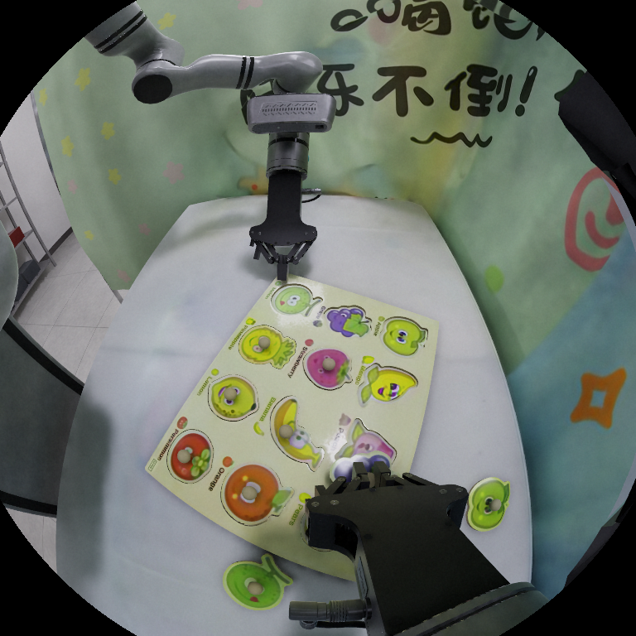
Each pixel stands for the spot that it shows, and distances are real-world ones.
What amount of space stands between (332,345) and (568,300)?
0.275 meters

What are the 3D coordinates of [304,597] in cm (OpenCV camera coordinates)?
(-1.1, 23.3, 11.6)

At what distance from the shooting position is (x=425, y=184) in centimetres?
45.9

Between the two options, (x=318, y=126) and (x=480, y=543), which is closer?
(x=480, y=543)

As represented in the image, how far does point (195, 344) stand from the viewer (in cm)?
27.5

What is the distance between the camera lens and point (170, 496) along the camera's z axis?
0.543 ft

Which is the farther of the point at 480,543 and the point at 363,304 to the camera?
the point at 363,304

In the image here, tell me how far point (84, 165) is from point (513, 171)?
919mm

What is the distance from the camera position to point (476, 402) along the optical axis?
0.765 ft

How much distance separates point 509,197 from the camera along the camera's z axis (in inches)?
9.94

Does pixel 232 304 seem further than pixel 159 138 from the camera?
No

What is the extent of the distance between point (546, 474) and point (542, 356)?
0.139 meters

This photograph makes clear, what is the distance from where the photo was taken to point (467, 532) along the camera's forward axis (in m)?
0.145

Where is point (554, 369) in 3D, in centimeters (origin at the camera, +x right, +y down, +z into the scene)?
(25.3, 5.5, 18.1)

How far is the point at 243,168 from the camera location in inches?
18.13

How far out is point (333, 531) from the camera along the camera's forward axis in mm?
89

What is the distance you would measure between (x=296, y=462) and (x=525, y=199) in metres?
0.408
